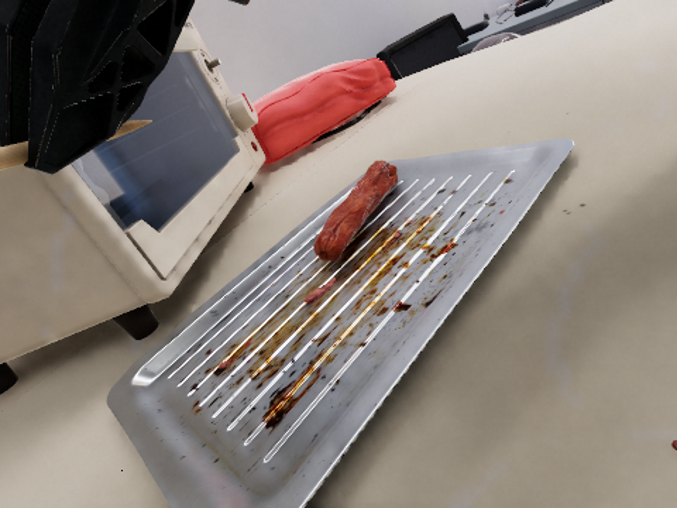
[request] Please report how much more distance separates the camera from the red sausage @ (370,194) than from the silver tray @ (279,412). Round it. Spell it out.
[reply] ten centimetres
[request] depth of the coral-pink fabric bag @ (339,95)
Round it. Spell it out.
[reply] fifty centimetres
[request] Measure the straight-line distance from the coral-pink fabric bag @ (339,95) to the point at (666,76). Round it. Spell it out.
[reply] thirty-five centimetres
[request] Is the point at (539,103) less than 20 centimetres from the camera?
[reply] no
